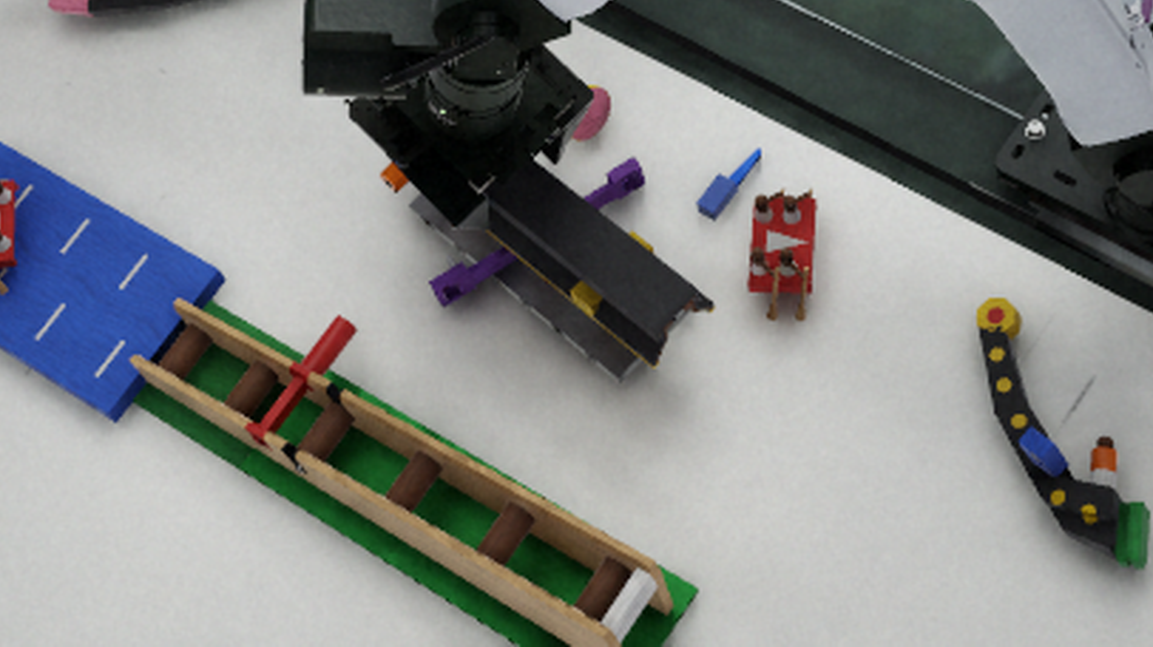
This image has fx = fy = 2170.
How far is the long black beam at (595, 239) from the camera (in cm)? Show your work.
Physical span ≈ 4.1 cm
Edges: (570, 271), (611, 221)
Apparent span = √((611 - 570)² + (271 - 221)²) = 65 px
Distance = focal length × physical span / apparent span = 2170 × 4.1 / 65 = 136.9 cm
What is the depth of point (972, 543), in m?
1.30
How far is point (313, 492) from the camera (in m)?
1.40
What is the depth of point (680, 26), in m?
1.51
